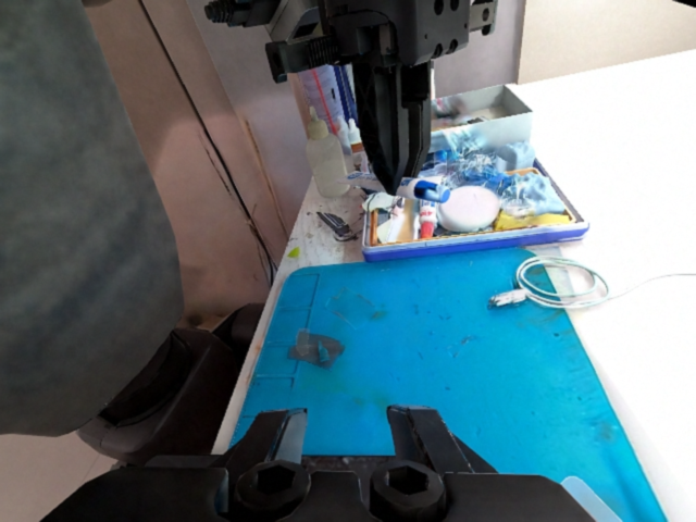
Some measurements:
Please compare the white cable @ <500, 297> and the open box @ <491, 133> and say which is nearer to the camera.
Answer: That would be the white cable.
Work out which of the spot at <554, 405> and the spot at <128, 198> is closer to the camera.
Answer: The spot at <554, 405>, it seems.
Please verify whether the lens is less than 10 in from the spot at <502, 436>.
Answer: yes
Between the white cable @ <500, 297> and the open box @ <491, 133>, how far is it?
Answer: approx 6.8 in
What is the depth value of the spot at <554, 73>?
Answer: 19.3 in.
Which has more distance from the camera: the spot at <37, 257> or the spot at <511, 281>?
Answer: The spot at <511, 281> is further away.
